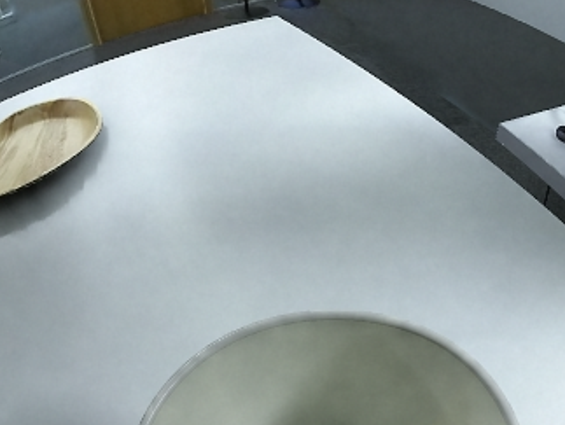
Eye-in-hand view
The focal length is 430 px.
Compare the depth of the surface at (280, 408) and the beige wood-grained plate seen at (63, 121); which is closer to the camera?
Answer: The surface at (280, 408).
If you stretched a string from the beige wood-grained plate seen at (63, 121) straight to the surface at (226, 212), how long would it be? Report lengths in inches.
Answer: 14.3 inches.
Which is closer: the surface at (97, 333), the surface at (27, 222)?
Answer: The surface at (97, 333).
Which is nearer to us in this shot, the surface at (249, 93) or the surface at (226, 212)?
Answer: The surface at (226, 212).
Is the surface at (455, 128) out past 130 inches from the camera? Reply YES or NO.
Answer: NO.
